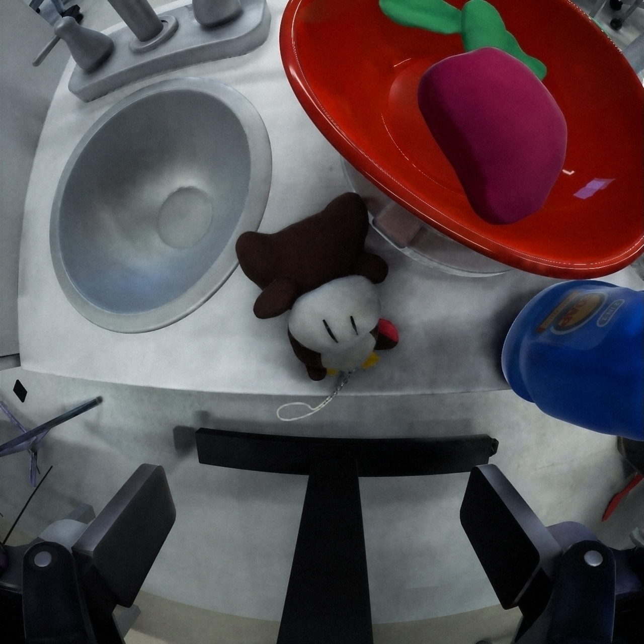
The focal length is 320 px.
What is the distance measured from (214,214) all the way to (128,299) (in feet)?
0.280

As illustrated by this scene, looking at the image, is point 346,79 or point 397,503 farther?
point 397,503

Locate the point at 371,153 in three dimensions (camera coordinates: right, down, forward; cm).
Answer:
(1.7, -5.8, 9.9)

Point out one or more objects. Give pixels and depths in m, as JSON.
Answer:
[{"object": "pink plush radish", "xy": [522, 119], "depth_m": 0.071}, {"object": "grey sink basin", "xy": [115, 224], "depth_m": 0.200}, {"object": "grey tap", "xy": [147, 20], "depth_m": 0.111}, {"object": "tap knob", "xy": [97, 44], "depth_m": 0.115}]

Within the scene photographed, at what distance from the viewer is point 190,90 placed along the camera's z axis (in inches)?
5.80

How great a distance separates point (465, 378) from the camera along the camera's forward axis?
0.483ft

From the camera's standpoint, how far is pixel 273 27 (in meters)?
0.142

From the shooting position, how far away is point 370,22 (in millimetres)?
96

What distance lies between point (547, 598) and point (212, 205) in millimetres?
258

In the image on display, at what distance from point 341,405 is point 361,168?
0.556 m

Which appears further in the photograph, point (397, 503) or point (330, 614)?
point (397, 503)

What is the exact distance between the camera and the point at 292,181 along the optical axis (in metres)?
0.147

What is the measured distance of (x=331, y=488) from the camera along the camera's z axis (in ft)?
1.382

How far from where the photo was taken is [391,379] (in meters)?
0.149

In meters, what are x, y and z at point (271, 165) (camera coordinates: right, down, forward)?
(-0.026, -0.080, 0.147)

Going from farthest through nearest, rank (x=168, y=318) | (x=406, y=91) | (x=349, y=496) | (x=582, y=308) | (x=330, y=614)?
(x=349, y=496) → (x=330, y=614) → (x=168, y=318) → (x=406, y=91) → (x=582, y=308)

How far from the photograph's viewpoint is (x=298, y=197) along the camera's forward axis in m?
0.148

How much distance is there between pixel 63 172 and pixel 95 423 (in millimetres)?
706
